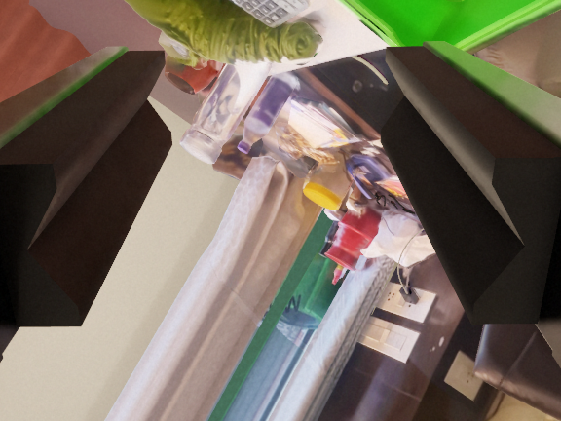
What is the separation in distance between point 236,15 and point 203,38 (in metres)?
0.072

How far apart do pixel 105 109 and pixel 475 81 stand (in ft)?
0.176

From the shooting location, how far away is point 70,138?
69mm

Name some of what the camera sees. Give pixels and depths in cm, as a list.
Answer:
- purple label bottle (266, 104): 129.7 cm
- clear jar (232, 98): 119.6 cm

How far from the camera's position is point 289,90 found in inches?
51.98

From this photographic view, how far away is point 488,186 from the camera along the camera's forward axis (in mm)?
67

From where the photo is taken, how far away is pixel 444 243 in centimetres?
8.1

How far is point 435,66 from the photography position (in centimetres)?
10.3

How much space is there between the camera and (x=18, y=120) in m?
0.073

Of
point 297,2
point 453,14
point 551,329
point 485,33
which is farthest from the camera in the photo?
point 297,2

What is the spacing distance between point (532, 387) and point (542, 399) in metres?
0.033

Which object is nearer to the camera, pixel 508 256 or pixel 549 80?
pixel 508 256

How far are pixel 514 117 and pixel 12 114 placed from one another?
0.062 m

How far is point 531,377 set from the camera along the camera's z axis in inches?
55.06

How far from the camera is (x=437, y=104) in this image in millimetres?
83

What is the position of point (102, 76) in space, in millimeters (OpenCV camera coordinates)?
(-29, -22, 100)

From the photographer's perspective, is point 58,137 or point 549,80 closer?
point 58,137

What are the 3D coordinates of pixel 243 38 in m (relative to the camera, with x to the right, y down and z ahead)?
(-0.064, -0.300, 1.054)
